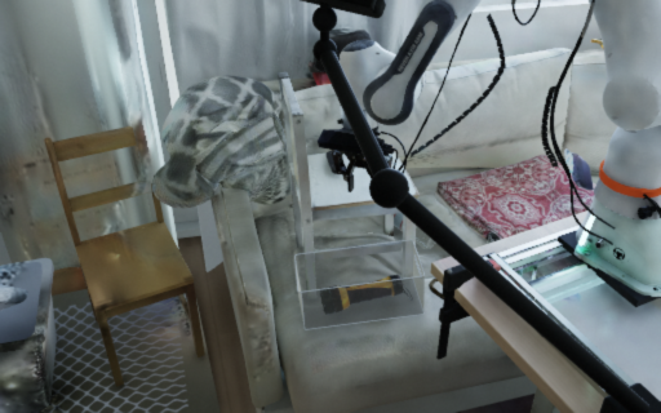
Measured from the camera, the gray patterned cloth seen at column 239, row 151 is 1.8 metres away.
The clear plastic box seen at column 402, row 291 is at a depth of 1.6 metres.
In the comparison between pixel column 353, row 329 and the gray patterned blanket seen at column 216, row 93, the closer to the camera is pixel column 353, row 329.
